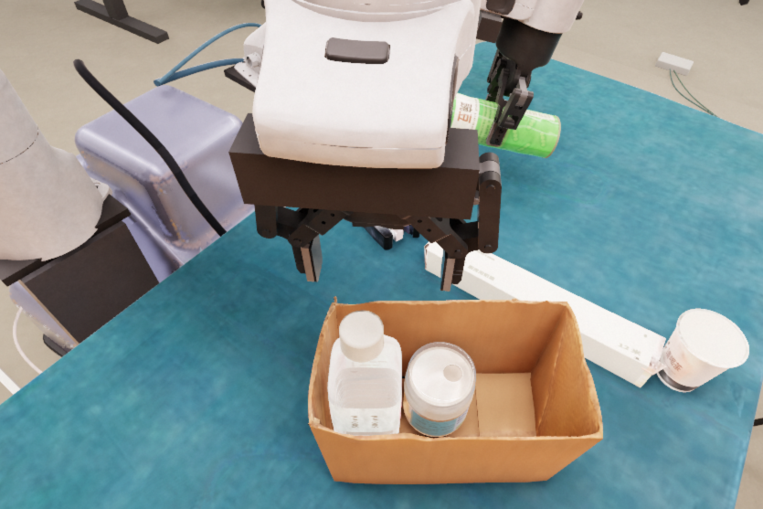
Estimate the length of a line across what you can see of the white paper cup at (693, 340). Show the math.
Physical size ~ 7.6 cm
Edge pixels: (680, 315), (713, 378)
Size in the image = sqrt((713 - 680)**2 + (378 - 315)**2) = 71 px
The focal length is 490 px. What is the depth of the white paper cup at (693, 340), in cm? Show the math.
Depth = focal length * physical size / size in the image = 490 * 7.6 / 71 = 52.5 cm
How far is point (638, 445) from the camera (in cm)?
54.3
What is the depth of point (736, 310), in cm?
67.2
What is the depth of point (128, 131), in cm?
78.6
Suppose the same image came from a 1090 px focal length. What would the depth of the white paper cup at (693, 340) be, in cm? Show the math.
Depth = focal length * physical size / size in the image = 1090 * 7.6 / 71 = 116.7 cm
